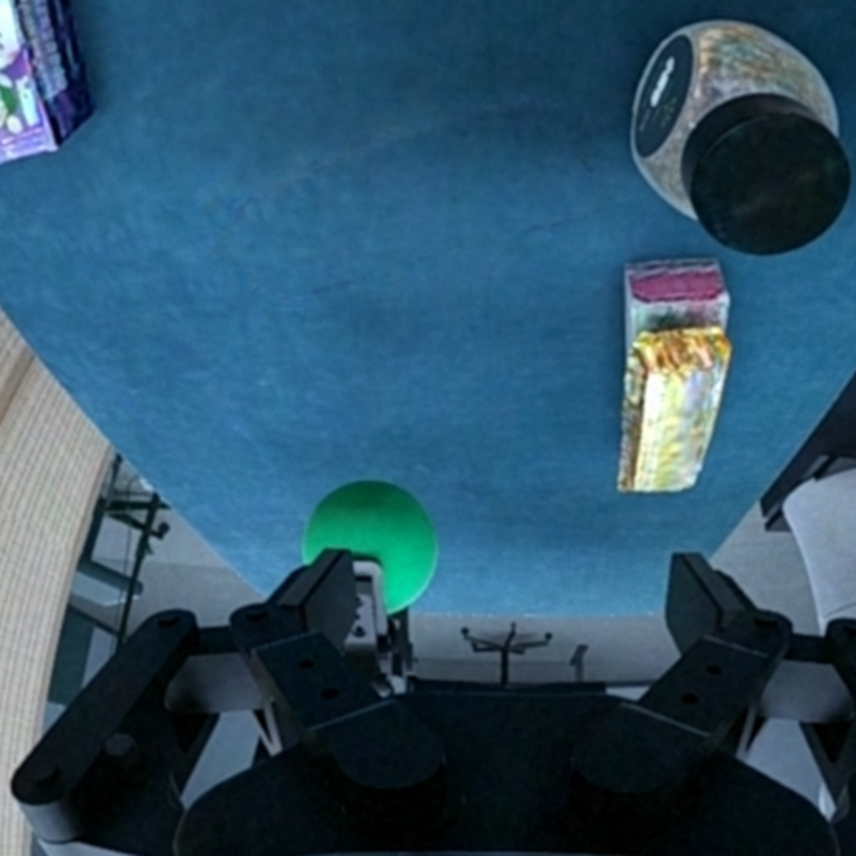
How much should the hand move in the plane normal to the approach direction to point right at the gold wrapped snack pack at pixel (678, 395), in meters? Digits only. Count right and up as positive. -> [0.102, 0.031]
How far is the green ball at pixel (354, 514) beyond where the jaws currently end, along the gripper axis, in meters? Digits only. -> 0.078
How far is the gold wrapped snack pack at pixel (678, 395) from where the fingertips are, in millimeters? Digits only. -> 225
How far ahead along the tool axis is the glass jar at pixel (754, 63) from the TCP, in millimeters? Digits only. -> 47
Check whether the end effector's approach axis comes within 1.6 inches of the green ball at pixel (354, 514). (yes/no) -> no
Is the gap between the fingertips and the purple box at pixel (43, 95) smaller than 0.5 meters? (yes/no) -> yes
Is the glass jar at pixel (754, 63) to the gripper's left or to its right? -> right
